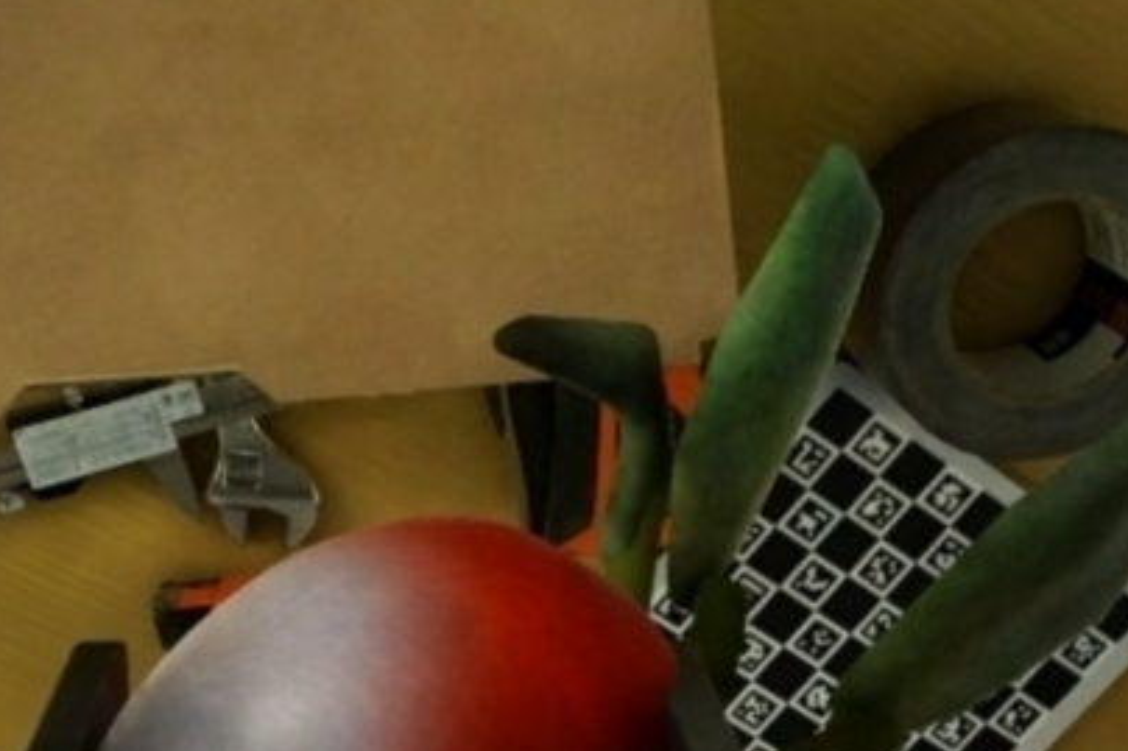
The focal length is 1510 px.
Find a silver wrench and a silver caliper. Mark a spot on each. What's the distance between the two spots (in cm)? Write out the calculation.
Silver wrench: at (238, 492), depth: about 57.2 cm
Silver caliper: at (46, 453), depth: about 55.7 cm
Gap in the image plane: about 7.1 cm
Depth gap = 57.2 - 55.7 = 1.5 cm
Straight-line distance = sqrt(gap in the image plane^2 + depth gap^2) = sqrt(7.1^2 + 1.5^2) = 7.3 cm
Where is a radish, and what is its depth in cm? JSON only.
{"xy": [434, 629], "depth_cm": 17.1}
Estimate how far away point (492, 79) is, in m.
0.29
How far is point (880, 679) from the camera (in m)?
0.21
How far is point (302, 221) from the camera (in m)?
0.28
